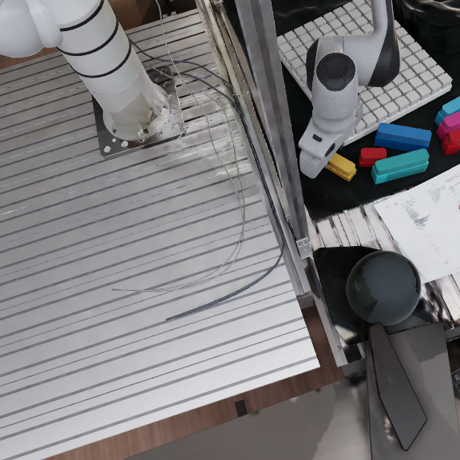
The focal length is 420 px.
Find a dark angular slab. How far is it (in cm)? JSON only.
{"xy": [398, 412], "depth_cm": 79.0}
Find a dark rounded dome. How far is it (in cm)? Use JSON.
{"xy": [359, 287], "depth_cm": 81.8}
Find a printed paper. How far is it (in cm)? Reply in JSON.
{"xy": [423, 206], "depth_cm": 97.2}
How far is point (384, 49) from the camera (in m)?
0.78
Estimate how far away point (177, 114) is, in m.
1.04
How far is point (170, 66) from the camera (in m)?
1.13
